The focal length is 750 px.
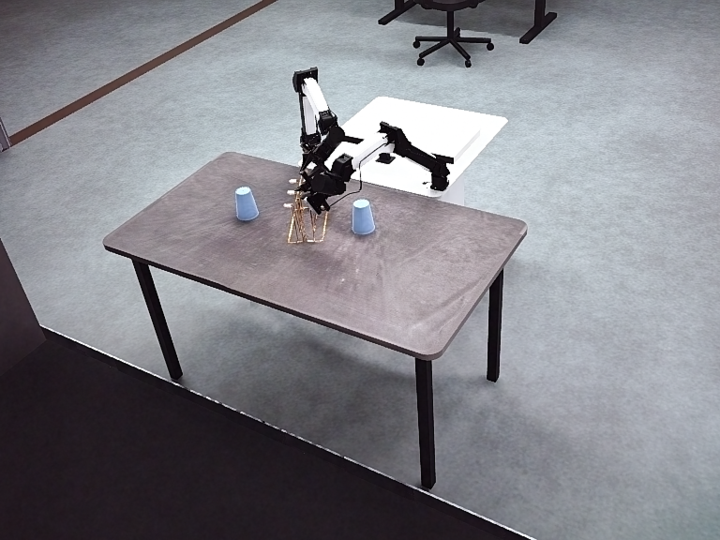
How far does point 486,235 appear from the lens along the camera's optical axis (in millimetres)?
2651

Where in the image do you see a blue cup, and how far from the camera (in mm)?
[360,217], 2681 mm

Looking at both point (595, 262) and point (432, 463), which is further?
point (595, 262)

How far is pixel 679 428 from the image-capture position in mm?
2845

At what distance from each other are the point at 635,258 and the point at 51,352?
2.816 m

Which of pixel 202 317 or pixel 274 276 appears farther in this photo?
pixel 202 317

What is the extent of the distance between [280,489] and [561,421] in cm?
110.3

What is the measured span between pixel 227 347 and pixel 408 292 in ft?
4.160

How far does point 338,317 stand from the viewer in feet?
7.770

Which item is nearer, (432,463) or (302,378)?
(432,463)

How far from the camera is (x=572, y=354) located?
3.199 meters

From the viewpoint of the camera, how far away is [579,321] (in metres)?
3.361

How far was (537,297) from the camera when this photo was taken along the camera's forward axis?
3.511m

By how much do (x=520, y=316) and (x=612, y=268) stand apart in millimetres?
578

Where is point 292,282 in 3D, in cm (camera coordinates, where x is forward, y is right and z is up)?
(252.9, -22.8, -4.2)

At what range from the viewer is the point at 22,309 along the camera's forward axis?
11.147ft

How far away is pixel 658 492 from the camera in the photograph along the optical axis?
8.643 ft

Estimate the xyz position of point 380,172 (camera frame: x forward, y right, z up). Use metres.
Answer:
(3.057, 0.082, 0.394)
